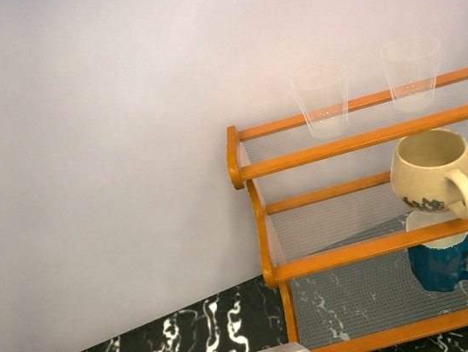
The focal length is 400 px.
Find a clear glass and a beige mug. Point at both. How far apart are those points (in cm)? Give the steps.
Clear glass: pixel (330, 118), depth ≈ 46.4 cm
Beige mug: pixel (429, 186), depth ≈ 48.5 cm
Difference across the image ≈ 14.4 cm
Depth difference = 48.5 - 46.4 = 2.1 cm
Straight-line distance = √(difference across the image² + depth difference²) = √(14.4² + 2.1²) = 14.6 cm
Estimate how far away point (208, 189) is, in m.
0.598
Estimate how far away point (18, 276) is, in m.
0.572
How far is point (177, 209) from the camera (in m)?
0.600
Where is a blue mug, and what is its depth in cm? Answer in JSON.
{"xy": [433, 271], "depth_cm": 55.5}
